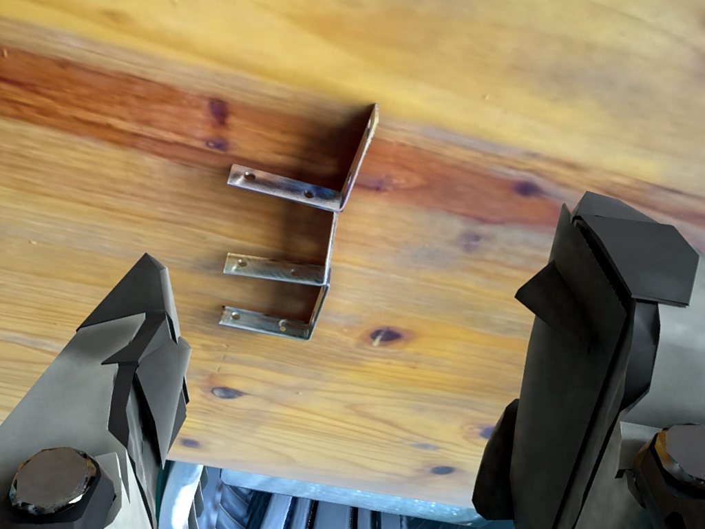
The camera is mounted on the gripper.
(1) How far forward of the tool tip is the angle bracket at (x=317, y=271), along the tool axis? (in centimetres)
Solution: 21.6 centimetres.
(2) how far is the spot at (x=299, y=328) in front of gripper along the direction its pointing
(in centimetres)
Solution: 22.8 centimetres.
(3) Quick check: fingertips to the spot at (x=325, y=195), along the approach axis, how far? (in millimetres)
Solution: 202 millimetres.
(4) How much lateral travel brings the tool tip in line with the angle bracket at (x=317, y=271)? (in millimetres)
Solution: Left by 21 millimetres.
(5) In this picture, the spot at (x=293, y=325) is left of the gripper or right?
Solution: Left.
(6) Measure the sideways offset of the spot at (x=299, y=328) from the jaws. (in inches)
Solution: Left by 1.4 inches.
